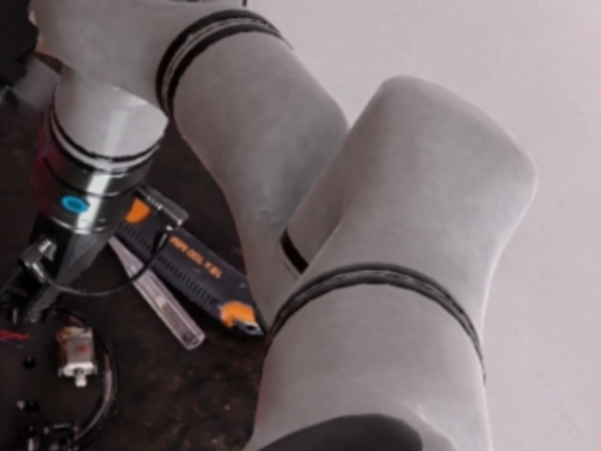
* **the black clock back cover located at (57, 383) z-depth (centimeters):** 112.2
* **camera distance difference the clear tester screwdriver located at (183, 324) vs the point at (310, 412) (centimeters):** 67.3
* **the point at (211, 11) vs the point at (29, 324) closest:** point at (211, 11)
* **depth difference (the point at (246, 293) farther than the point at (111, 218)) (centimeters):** 18.2
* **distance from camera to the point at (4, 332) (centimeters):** 111.9
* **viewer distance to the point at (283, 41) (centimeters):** 76.1
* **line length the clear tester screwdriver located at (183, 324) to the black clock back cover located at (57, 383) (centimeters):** 8.6
